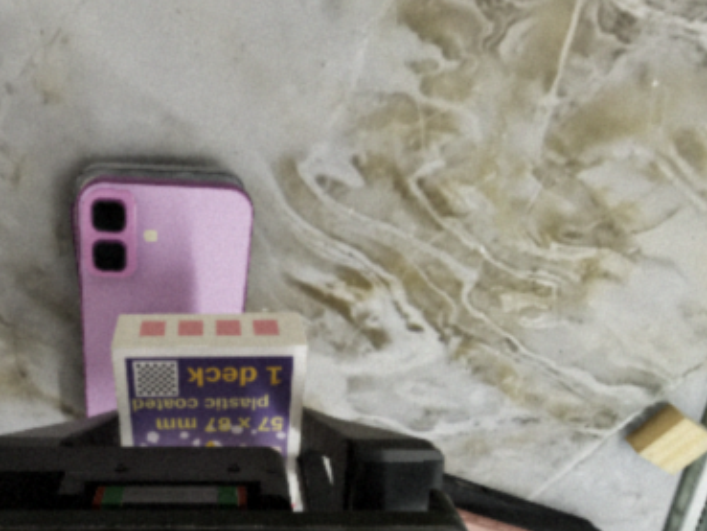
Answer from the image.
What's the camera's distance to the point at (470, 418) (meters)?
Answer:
0.347 m from the camera.
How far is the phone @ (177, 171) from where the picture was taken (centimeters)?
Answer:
It's 23.5 cm away.
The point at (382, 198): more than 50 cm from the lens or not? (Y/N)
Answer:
N
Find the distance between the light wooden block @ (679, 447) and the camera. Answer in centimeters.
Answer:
Its depth is about 36.5 cm.
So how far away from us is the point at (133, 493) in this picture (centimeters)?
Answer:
11.3 cm from the camera.
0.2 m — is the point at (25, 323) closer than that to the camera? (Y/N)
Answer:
N
